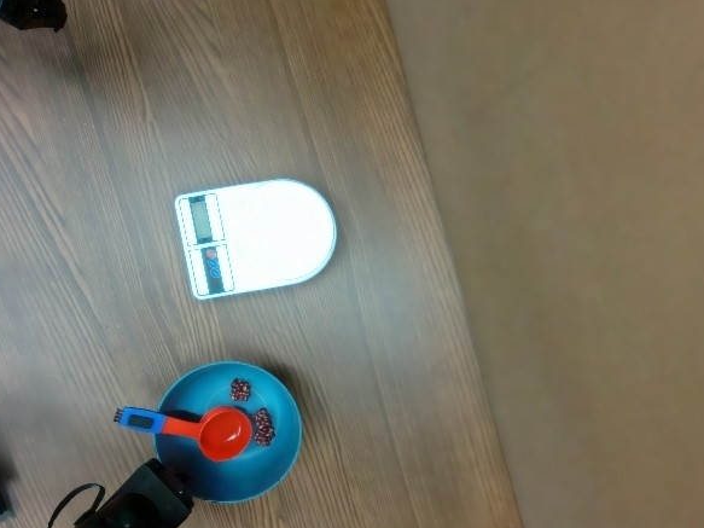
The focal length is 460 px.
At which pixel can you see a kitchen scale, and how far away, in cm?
(266, 225), 66.7 cm

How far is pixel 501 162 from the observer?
51.1cm

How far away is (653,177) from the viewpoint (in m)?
0.314

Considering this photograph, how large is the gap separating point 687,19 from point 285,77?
1.796 ft

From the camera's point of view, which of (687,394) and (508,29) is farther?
(508,29)

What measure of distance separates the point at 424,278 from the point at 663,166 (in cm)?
44.6

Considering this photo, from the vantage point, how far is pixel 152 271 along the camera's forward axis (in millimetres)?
684

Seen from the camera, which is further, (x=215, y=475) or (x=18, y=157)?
(x=18, y=157)

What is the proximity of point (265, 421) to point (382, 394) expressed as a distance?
0.226 meters

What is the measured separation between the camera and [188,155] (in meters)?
0.695

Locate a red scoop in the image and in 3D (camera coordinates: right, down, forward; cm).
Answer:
[219, 431], at (-16.8, 21.5, 56.8)

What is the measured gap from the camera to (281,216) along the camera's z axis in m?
0.670

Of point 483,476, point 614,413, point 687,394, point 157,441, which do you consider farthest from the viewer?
point 483,476

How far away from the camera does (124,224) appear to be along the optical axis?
2.236 feet

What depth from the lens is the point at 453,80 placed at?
578mm

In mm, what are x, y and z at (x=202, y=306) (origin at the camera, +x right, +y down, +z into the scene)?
(-225, 66, 691)

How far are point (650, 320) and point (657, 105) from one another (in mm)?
154

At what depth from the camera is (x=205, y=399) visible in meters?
0.576

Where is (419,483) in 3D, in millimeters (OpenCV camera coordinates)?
(111, 362, 724)
